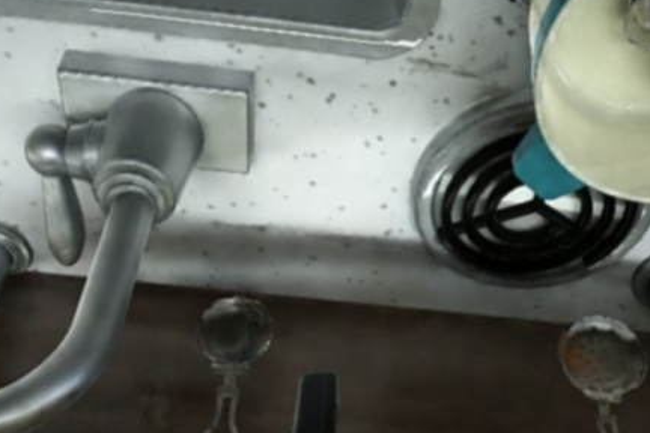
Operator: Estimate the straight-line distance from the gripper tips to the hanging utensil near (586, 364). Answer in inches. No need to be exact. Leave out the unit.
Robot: 11
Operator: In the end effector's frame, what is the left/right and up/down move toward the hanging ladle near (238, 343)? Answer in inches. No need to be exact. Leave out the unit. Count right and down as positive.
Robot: -4, 3
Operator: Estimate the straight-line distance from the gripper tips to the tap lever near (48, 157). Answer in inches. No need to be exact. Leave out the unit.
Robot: 11
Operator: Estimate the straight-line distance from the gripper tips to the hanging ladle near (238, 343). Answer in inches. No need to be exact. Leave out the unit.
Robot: 11
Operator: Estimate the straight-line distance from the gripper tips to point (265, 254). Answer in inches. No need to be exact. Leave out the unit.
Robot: 14
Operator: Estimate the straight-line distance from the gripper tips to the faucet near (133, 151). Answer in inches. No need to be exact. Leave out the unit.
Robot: 10
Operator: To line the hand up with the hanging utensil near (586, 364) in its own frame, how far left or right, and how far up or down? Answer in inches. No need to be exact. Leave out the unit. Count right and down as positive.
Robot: 4, 4
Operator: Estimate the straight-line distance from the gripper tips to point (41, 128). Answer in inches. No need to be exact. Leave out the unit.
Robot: 12
